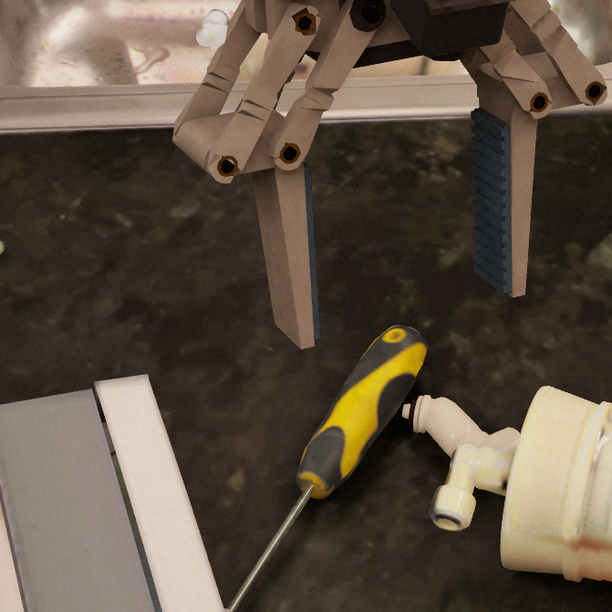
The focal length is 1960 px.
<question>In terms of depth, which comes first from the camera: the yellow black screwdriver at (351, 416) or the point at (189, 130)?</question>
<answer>the point at (189, 130)</answer>
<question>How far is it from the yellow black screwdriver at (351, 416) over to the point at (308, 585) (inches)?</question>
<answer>2.7in</answer>
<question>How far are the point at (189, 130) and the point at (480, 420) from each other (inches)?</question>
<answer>9.2in</answer>
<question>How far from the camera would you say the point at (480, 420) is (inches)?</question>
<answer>29.0in</answer>
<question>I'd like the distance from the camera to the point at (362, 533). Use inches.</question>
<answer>27.3in</answer>
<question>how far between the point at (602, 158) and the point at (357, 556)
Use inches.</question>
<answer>10.3in</answer>
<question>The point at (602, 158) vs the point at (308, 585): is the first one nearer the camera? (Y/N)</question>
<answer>N</answer>
